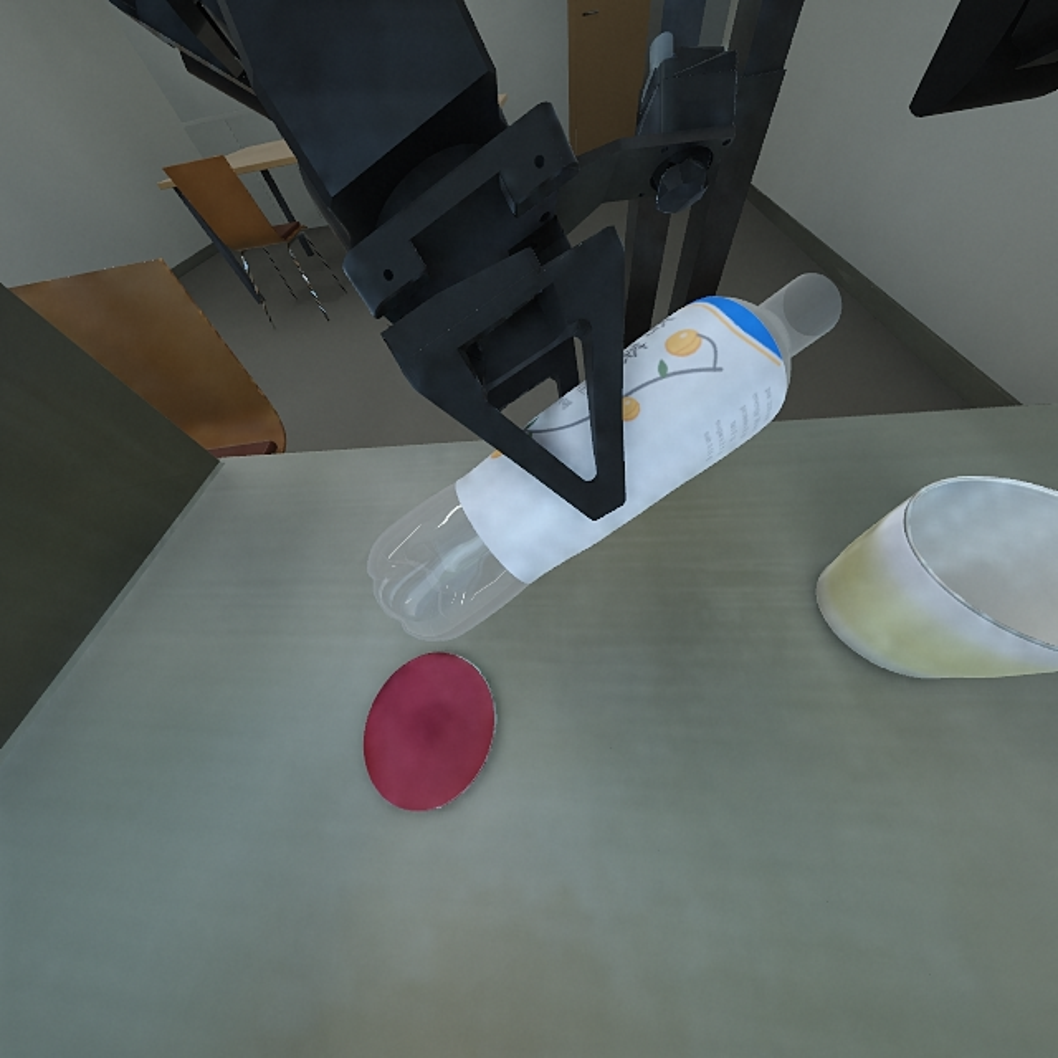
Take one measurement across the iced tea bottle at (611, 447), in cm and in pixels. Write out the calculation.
Real size ≈ 21.2 cm
Edge pixels: (383, 610), (836, 287)
Size in pixels = √((836 - 383)² + (610 - 287)²) = 556 px
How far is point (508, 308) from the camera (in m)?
0.083
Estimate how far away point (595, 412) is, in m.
0.104
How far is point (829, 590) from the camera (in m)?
0.212
